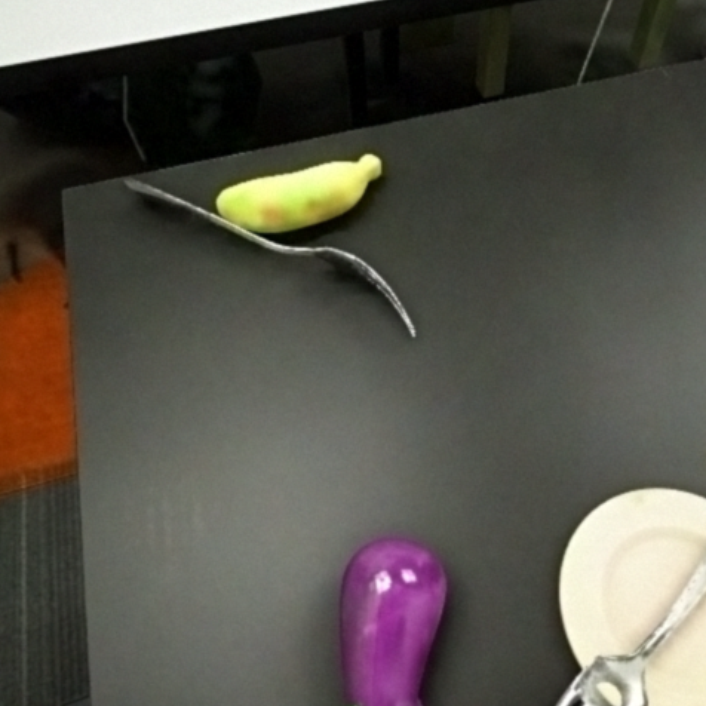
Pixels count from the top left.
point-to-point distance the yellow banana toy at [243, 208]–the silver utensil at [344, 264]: 6.2 centimeters.
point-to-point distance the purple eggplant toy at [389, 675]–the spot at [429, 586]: 3.2 centimeters.
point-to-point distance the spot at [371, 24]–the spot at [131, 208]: 40.6 centimeters.
